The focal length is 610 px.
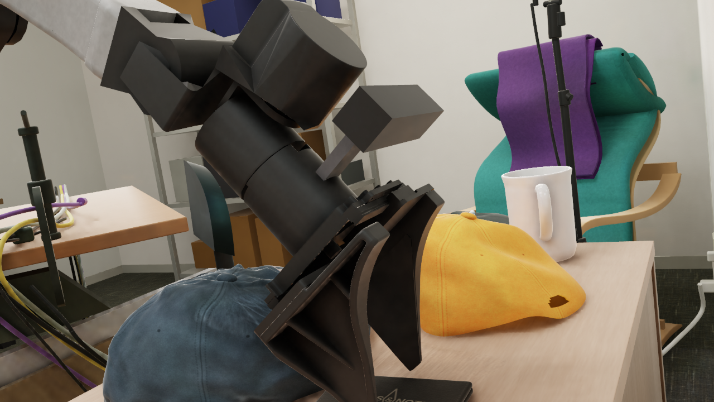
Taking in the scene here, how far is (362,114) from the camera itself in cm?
32.5

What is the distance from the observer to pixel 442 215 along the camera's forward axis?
0.580m

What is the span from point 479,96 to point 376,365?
1.900 meters

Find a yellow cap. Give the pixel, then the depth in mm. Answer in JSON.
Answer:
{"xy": [461, 290], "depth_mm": 506}

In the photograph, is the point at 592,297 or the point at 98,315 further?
the point at 98,315

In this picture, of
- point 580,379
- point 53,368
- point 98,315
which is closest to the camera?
point 580,379

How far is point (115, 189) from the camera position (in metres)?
1.277

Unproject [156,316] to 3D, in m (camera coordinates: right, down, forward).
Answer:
(-0.142, 0.082, 0.435)

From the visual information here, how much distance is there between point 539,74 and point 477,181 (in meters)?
0.445

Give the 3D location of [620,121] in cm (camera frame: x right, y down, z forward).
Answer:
(91.5, -27.5, 213.9)

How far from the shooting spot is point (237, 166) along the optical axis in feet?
1.266

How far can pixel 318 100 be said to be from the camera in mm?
370

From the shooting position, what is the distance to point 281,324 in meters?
0.350

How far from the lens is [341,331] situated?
14.01 inches

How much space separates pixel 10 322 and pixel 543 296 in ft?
1.948

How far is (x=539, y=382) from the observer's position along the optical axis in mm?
408

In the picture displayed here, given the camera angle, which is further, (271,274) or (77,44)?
(271,274)

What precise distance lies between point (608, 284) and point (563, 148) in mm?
1534
